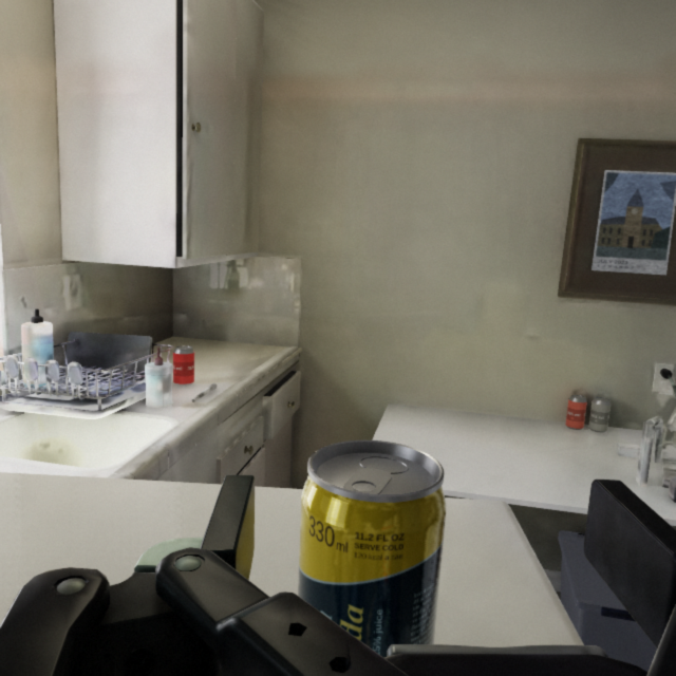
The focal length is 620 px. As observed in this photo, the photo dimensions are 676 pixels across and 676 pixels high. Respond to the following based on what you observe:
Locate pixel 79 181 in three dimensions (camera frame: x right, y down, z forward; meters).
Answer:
(-0.771, -0.468, 1.843)

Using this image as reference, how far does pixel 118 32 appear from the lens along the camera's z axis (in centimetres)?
173.6

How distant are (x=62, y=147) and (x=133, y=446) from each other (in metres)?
0.916

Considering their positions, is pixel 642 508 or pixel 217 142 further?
pixel 217 142

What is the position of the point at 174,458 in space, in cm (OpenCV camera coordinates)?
(-38.4, 28.5, 145.5)

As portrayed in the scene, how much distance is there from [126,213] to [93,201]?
0.367 feet

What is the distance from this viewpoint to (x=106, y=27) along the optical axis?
1.741 m

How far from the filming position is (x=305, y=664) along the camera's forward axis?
0.079 meters

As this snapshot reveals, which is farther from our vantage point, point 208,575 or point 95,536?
point 95,536

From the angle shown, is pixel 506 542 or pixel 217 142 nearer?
pixel 506 542

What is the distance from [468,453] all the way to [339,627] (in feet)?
6.611

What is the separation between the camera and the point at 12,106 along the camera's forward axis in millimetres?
1659

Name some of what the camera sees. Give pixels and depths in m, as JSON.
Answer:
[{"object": "red can", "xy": [184, 365], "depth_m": 1.917}, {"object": "dish rack", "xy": [50, 398], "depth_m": 1.699}]

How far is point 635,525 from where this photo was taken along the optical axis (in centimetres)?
13.5

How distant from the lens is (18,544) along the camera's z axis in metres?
0.432

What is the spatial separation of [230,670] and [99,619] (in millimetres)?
25

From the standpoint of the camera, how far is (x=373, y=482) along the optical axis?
0.235m

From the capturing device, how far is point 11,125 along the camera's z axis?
1.661m
